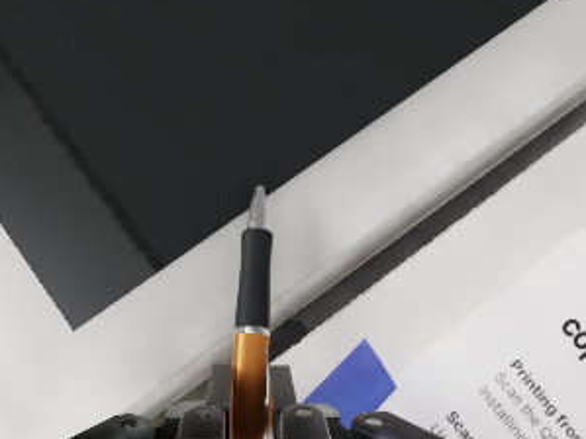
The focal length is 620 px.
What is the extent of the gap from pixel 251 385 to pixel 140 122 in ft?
0.427

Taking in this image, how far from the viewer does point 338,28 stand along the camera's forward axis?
29.0 cm

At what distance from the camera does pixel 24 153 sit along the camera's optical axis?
0.857 ft

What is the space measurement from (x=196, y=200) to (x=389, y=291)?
91 millimetres

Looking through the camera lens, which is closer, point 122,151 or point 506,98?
point 122,151

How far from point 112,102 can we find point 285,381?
0.151m

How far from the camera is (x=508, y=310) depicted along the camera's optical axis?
0.888ft

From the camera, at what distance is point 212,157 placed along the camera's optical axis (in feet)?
0.874

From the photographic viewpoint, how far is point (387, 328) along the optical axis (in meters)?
0.265

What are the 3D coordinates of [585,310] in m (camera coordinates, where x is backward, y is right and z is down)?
(-0.273, 0.124, 0.040)

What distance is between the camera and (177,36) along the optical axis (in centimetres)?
28.4

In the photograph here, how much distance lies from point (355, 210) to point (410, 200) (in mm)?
24

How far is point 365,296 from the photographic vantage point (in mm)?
269

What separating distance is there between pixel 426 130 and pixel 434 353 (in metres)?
0.096

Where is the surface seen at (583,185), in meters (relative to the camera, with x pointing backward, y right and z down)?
(-0.292, 0.129, -0.014)

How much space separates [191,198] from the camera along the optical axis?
0.260 metres

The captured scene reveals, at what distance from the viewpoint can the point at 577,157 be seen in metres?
0.296

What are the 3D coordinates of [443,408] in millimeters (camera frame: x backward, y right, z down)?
(-256, 62, 78)
